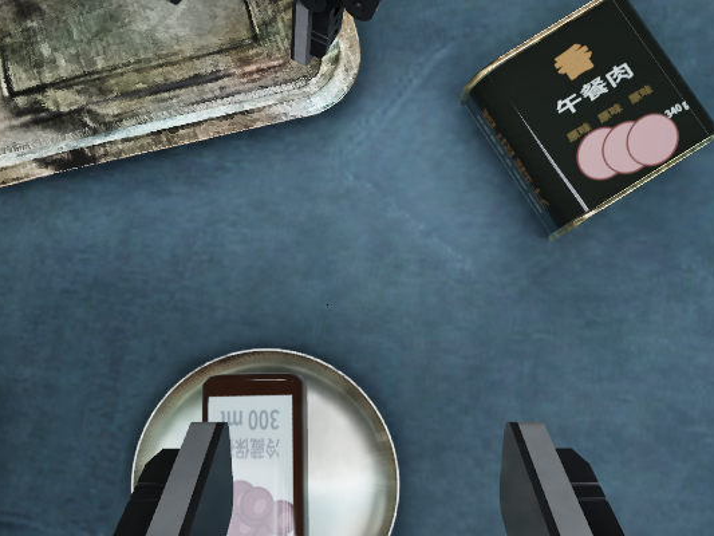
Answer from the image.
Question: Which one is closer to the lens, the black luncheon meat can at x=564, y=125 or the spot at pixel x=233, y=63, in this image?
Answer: black luncheon meat can at x=564, y=125

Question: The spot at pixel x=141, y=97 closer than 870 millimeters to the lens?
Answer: Yep.

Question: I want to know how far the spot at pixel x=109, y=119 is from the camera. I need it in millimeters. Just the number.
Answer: 424

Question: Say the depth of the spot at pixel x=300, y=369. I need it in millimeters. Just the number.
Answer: 402

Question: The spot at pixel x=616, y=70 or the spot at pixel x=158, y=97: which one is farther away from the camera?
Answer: spot at pixel x=158, y=97

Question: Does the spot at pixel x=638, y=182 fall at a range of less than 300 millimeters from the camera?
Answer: Nope.

